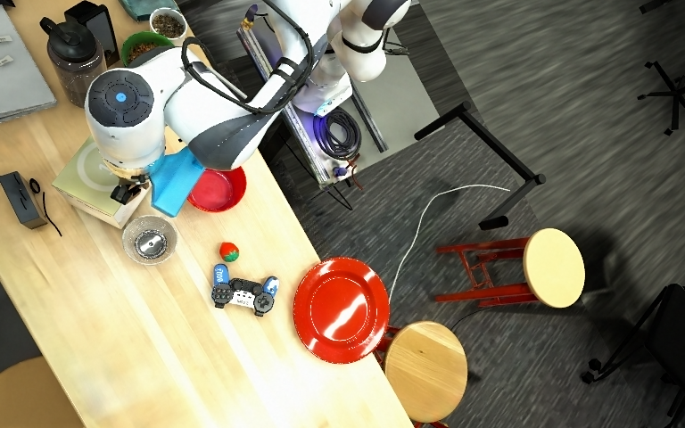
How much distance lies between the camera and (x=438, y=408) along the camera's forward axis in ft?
4.849

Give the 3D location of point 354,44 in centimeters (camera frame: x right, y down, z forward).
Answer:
(2.8, -39.3, 99.7)

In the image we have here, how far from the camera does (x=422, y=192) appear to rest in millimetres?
2447

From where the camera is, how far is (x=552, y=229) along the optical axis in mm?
1859

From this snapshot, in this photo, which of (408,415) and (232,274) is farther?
(408,415)

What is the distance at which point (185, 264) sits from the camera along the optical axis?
0.960 meters

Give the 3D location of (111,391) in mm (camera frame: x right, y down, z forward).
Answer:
(-460, 355, 858)

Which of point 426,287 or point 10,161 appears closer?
point 10,161

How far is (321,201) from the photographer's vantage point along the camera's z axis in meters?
2.195

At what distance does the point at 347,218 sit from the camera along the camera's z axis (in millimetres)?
2230

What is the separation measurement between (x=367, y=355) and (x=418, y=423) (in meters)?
1.104

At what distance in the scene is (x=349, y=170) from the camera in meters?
1.420

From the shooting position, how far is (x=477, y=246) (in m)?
2.110

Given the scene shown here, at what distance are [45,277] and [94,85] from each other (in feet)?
1.799

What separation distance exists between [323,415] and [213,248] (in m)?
0.470

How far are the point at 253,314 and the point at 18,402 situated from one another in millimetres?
629

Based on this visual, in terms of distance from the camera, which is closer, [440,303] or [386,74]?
[386,74]
